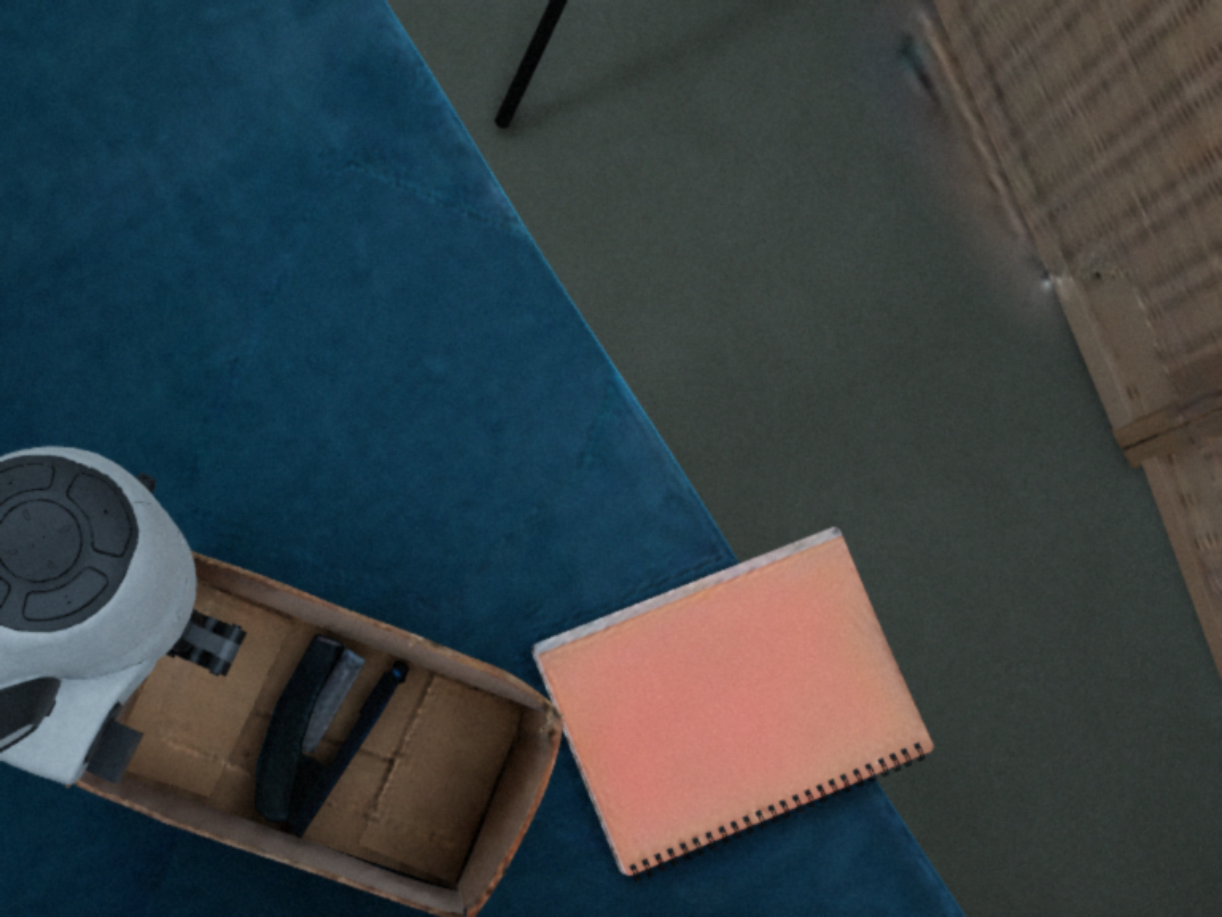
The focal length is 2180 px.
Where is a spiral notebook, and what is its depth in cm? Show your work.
Location: (710, 721)
Edges: (577, 766), (886, 640)
Span in the image = √((886 − 577)² + (766 − 640)²) = 334 px
Real span ≈ 20.4 cm
Distance = focal length × real span / span in the image = 2180 × 20.4 / 334 = 133.1 cm
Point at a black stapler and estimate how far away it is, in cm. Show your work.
Location: (304, 721)
Edges: (267, 821), (360, 656)
Span in the image = √((360 − 267)² + (821 − 656)²) = 189 px
Real span ≈ 10.8 cm
Distance = focal length × real span / span in the image = 2180 × 10.8 / 189 = 124.6 cm
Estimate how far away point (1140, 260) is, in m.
1.934
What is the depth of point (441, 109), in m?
1.350
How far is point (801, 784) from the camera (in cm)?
131.2
